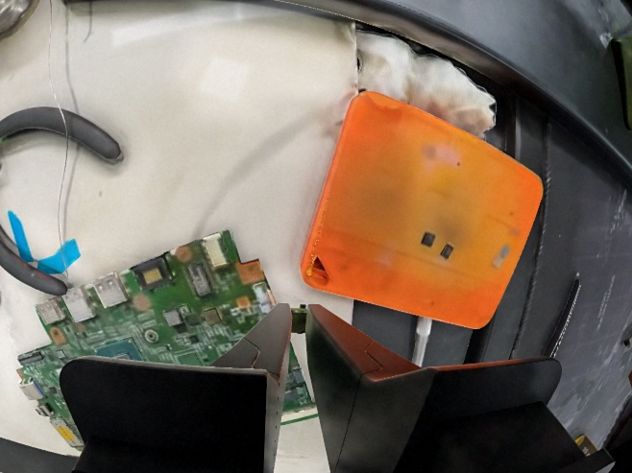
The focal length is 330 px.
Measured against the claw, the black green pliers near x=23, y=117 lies left.
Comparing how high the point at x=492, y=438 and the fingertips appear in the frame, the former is lower.
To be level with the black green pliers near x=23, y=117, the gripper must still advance 1.7 cm.
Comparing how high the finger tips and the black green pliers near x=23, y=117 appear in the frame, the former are lower.
